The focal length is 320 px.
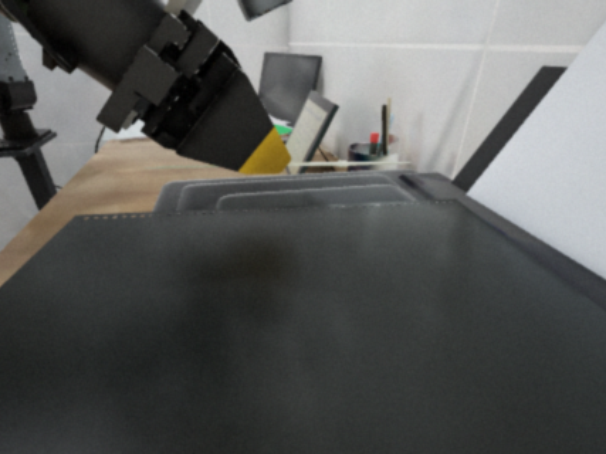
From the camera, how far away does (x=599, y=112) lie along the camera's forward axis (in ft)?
0.719

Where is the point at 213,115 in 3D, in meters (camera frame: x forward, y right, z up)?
(0.183, -0.049, 0.062)

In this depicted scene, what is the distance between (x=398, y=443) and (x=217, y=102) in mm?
177

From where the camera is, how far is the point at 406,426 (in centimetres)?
10.5

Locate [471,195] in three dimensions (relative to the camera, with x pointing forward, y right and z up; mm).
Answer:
(288, 159, 30)

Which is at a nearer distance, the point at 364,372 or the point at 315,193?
the point at 364,372

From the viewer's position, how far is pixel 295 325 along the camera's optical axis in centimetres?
14.5

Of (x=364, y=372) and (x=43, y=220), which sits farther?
(x=43, y=220)

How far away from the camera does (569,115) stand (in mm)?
237

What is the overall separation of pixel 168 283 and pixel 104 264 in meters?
0.043

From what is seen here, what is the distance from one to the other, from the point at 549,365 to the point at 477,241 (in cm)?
9.9

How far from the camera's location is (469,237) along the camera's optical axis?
215 millimetres

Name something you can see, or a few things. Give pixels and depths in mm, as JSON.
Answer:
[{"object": "black framed plaque", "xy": [317, 108], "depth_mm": 689}, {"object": "long thin white strip", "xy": [342, 163], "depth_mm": 240}]

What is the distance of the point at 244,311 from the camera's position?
154 mm

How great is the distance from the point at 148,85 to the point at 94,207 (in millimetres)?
513

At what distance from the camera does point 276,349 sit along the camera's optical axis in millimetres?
134

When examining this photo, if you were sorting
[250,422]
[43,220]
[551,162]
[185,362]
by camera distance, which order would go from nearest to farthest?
[250,422], [185,362], [551,162], [43,220]

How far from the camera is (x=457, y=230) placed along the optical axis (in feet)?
0.734
